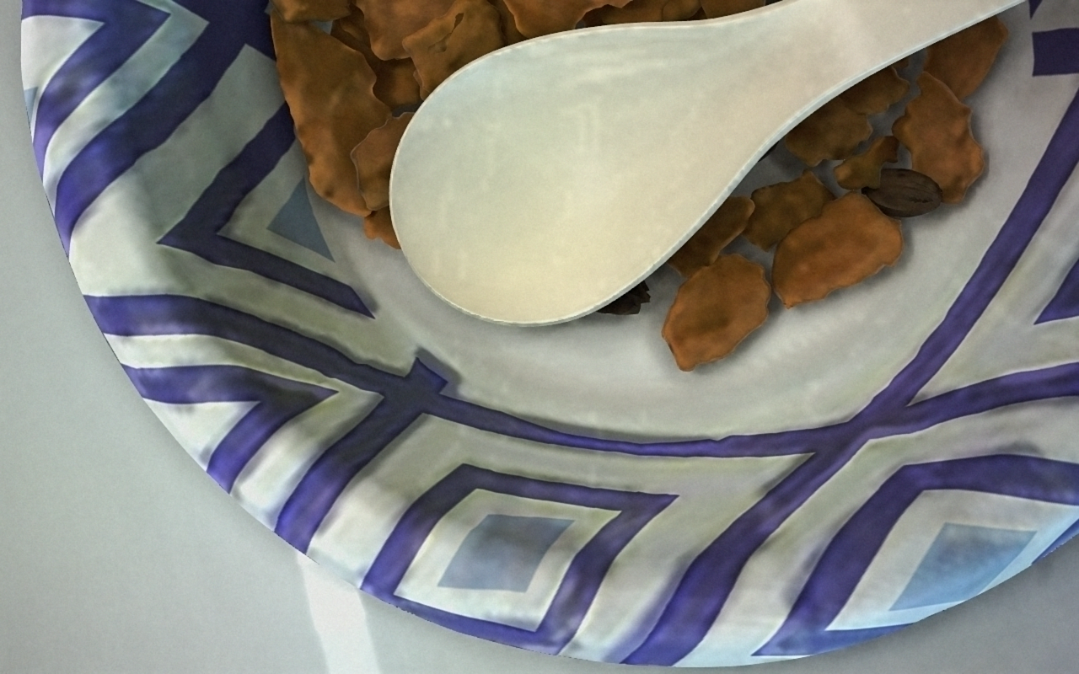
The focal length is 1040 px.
The straight-line distance between the bran flake @ (695, 339) and the white spoon @ (551, 182) is 3 cm.
The longest side of the bran flake @ (695, 339) is approximately 2 cm.
From the image, the width of the bran flake @ (695, 339) is estimated at 1 cm.
